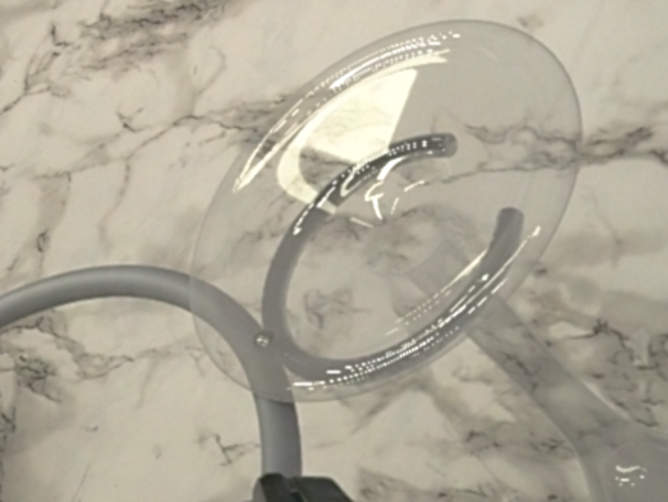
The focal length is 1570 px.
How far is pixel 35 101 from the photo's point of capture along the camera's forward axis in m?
0.823

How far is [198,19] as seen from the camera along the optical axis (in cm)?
76.6

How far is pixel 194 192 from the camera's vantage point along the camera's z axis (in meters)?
0.695

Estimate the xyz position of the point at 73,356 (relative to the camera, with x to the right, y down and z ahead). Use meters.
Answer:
(-0.114, 0.046, 0.687)

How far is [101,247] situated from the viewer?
0.717 m

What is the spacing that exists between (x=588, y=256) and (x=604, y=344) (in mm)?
36

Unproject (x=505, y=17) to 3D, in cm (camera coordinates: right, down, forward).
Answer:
(6.8, -9.3, 62.6)

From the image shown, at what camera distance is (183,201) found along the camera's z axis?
0.696 metres

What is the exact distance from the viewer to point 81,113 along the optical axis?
2.586ft

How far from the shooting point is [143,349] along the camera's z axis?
2.165 feet

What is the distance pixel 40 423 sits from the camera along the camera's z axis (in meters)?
0.677
